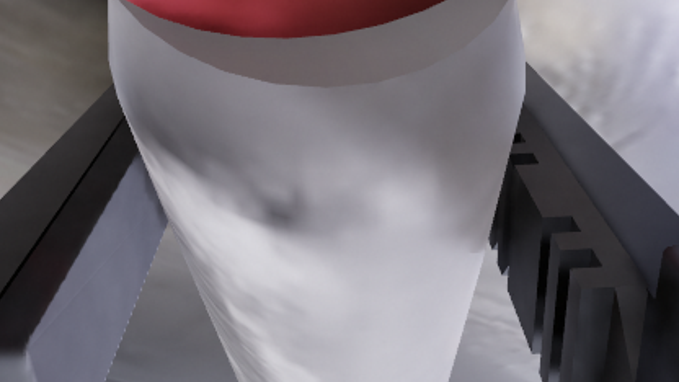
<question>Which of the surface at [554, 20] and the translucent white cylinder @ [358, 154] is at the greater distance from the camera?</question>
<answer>The surface at [554, 20]</answer>
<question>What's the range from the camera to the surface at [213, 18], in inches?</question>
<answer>Approximately 1.5 inches</answer>
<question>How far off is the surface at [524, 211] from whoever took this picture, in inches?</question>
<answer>Approximately 2.1 inches</answer>
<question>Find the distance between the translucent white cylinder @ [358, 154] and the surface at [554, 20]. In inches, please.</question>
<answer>Approximately 2.9 inches</answer>
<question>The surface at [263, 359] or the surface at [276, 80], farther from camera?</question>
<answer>The surface at [263, 359]</answer>
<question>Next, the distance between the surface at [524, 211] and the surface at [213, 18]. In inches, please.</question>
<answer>Approximately 1.1 inches</answer>
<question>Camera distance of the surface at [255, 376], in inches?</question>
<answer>Approximately 3.1 inches</answer>
